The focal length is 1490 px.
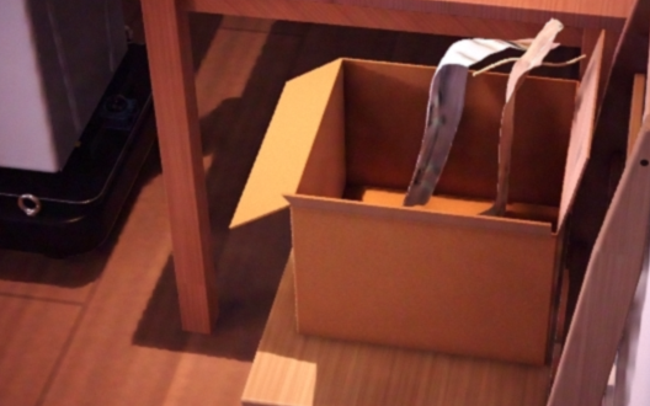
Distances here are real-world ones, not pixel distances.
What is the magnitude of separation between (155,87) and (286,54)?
0.985 m

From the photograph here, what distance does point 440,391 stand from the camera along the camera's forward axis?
1841 mm

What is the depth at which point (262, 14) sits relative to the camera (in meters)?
2.112

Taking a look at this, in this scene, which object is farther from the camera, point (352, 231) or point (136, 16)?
point (136, 16)

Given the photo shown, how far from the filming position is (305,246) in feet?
5.967

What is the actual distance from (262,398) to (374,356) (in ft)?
0.510

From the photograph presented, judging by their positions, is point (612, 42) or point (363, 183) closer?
point (612, 42)

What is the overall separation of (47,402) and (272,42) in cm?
108.5

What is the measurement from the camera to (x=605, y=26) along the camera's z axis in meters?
1.936

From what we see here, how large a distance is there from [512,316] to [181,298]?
82.7 cm

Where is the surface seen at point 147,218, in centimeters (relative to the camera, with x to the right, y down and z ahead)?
(-33.2, 2.9, 278.4)

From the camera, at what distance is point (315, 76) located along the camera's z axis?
2.011m

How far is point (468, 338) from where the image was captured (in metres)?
1.862

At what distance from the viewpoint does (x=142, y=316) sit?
258.5cm

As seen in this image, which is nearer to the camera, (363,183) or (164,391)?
(363,183)

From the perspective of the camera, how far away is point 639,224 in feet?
5.070

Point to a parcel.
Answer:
(405, 179)

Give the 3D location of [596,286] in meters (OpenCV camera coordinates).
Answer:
(0.294, 0.090, 1.613)
